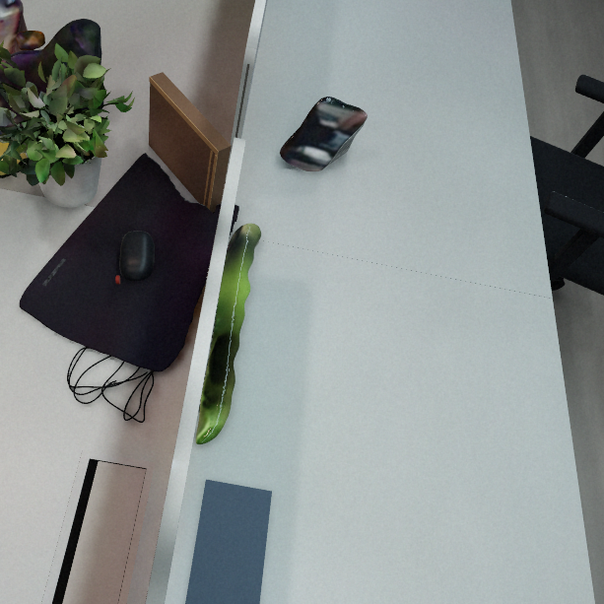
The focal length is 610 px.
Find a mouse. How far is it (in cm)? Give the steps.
Pixel: (135, 242)
Opposite edges: (120, 255), (154, 255)
Size in the image = 154 - 120 = 34 px
Real size ≈ 6.3 cm
Depth = focal length * real size / size in the image = 610 * 6.3 / 34 = 113.0 cm
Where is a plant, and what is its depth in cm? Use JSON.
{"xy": [63, 175], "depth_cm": 102.2}
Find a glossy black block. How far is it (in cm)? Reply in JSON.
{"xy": [326, 115], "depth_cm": 127.3}
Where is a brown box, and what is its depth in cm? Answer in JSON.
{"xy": [207, 166], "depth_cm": 115.8}
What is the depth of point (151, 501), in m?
0.96
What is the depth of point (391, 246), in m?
1.28
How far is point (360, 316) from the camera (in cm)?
118.2
